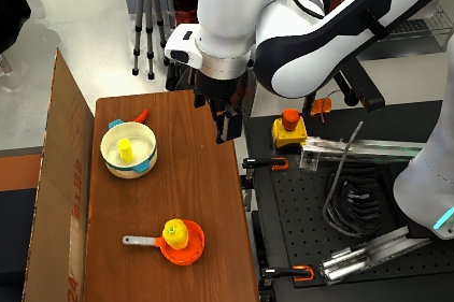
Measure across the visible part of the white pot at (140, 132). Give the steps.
Physical size ≈ 13.1 cm
Opposite edges: (123, 178), (133, 122)
Size in pixels = √((133 - 123)² + (178 - 122)²) = 57 px
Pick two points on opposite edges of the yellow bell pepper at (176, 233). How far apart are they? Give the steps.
Physical size ≈ 5.7 cm
Opposite edges: (166, 223), (187, 244)
Size in pixels = √((187 - 166)² + (244 - 223)²) = 30 px
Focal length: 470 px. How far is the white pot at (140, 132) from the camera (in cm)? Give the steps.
Depth = focal length × physical size / size in pixels = 470 × 13.1 / 57 = 108.0 cm
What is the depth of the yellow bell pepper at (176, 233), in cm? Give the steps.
Depth = focal length × physical size / size in pixels = 470 × 5.7 / 30 = 89.3 cm
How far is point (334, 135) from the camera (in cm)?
114.2
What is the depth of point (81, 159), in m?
1.10
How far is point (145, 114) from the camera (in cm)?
113.5
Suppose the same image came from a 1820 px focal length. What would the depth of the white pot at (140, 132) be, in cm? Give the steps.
Depth = focal length × physical size / size in pixels = 1820 × 13.1 / 57 = 418.3 cm
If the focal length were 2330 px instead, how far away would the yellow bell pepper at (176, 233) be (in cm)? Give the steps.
Depth = focal length × physical size / size in pixels = 2330 × 5.7 / 30 = 442.7 cm
